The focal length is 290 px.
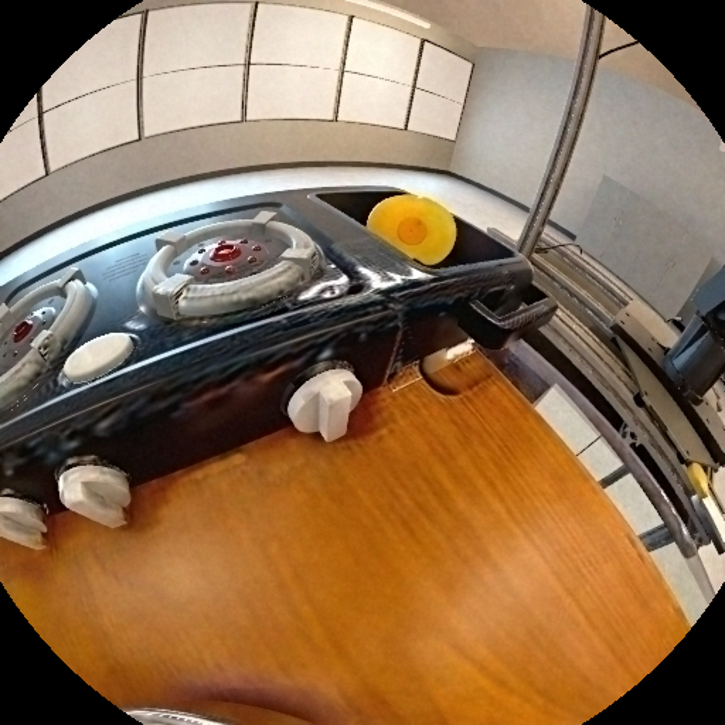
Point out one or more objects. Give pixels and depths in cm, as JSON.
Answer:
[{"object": "stove knob", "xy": [109, 499], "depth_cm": 6.5}, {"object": "white stove button", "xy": [113, 346], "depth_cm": 7.2}]

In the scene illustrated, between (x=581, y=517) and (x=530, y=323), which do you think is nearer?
(x=581, y=517)

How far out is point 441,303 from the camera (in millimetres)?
121

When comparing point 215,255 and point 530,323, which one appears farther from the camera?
point 530,323

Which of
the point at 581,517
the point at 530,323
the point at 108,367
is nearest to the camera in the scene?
the point at 108,367

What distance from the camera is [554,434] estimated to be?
12.7 cm

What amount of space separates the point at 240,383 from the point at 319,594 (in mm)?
72

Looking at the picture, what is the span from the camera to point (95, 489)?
58mm

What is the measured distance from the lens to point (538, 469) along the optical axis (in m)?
0.112

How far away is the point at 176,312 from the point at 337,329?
0.058 m

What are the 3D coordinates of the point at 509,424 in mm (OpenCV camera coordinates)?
(72, 30, 128)

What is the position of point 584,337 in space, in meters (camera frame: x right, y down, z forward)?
(0.199, -0.022, 0.208)

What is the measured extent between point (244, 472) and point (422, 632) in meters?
0.086

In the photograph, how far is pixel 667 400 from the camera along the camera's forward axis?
15.5cm

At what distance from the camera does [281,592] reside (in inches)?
2.77

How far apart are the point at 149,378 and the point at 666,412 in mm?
324

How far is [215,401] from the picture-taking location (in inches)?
3.14

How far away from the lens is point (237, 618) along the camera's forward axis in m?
0.061
